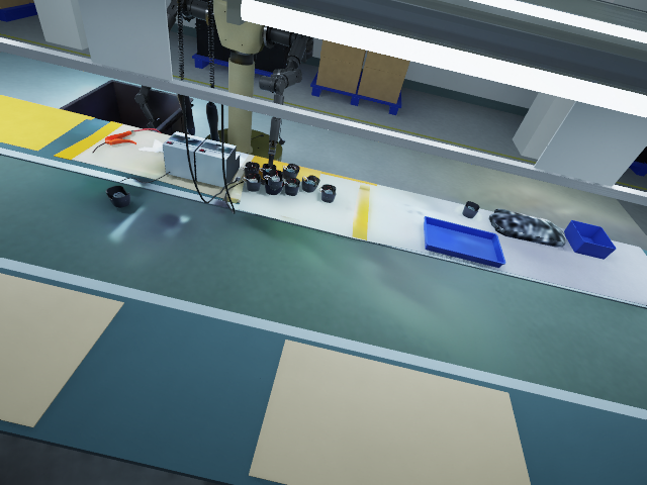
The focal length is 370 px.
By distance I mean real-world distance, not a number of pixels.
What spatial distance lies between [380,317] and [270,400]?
1.547ft

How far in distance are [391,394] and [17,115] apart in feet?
6.84

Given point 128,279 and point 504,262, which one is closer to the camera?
point 128,279

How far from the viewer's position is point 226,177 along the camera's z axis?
158.6 centimetres

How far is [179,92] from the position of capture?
0.97 meters

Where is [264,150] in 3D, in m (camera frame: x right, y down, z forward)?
(-0.435, -0.680, 2.690)

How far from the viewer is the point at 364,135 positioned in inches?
38.19

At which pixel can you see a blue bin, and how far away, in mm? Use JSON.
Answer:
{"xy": [594, 248], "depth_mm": 1707}

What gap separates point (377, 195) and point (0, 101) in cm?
193.0

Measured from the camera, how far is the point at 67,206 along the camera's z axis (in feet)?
4.53

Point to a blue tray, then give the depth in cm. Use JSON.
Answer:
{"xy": [487, 247], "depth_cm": 164.6}

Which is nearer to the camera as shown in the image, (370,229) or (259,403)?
(259,403)

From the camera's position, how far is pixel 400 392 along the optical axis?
105.4 centimetres

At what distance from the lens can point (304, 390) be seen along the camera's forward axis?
1.01 metres

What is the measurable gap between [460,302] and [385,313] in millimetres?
319

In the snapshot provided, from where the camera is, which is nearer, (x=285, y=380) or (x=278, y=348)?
(x=285, y=380)

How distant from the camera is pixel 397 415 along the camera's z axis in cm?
100.2

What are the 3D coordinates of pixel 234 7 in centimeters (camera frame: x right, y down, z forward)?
(-10.6, -27.8, 43.2)

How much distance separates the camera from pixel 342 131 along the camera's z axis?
0.97 meters
